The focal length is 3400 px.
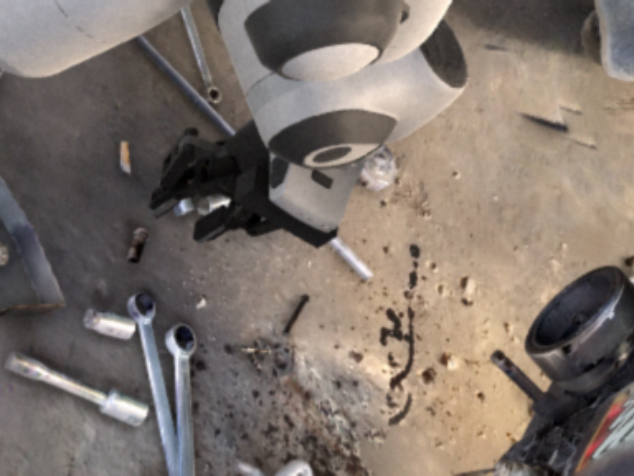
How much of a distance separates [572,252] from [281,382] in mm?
434

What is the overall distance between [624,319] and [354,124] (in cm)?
33.0

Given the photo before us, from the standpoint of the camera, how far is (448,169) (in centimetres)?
327.7

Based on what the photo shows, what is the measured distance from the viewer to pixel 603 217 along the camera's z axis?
11.155 feet

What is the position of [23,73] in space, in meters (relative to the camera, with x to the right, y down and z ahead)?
(-0.202, -0.113, 2.346)

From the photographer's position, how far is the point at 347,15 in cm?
225.8

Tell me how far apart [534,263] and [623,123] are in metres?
0.23

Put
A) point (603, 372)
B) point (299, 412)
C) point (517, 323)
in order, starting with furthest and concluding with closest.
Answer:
point (517, 323), point (299, 412), point (603, 372)

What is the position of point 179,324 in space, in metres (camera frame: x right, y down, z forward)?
(-0.121, 0.076, 2.972)

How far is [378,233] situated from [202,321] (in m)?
0.25

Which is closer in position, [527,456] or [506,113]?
[527,456]

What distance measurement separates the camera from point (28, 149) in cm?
294.3

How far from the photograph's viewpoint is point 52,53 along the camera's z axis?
232.1cm

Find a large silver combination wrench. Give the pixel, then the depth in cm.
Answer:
(184, 369), 296.1 cm

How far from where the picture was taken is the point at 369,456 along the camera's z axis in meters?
3.08

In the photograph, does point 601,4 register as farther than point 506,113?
No

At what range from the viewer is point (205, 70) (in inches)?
122.16

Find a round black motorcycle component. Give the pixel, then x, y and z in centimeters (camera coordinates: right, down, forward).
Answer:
(577, 318), at (22.0, 6.8, 288.0)

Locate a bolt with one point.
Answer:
(134, 250)

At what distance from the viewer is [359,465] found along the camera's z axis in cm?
307.3
